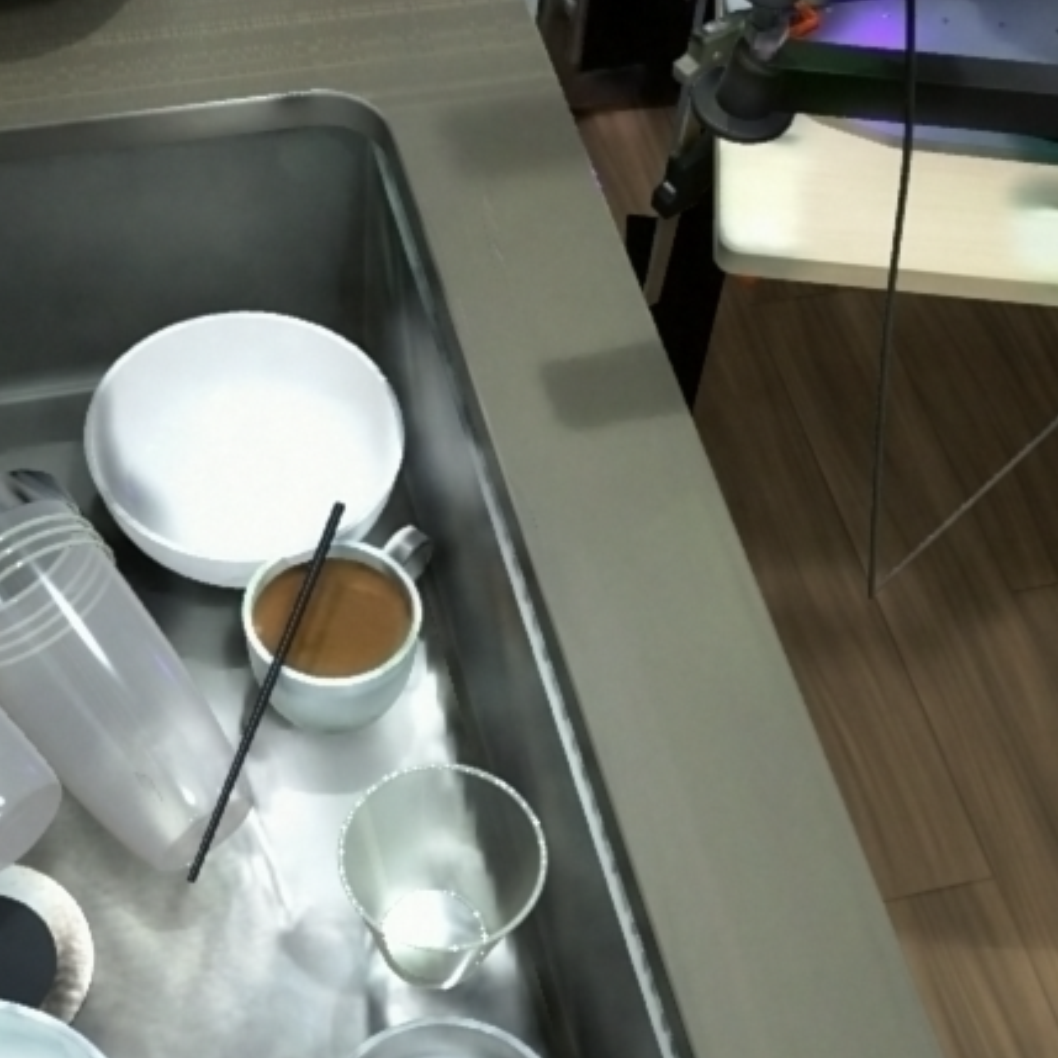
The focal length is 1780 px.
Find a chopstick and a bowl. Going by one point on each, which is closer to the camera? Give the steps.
Chopstick: pixel (329, 533), depth: about 90.4 cm
Bowl: pixel (171, 425), depth: about 99.7 cm
Comparison: 90.4 < 99.7
Closer: chopstick
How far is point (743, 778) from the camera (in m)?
0.723
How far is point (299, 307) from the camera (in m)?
1.027
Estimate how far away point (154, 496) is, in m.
0.980
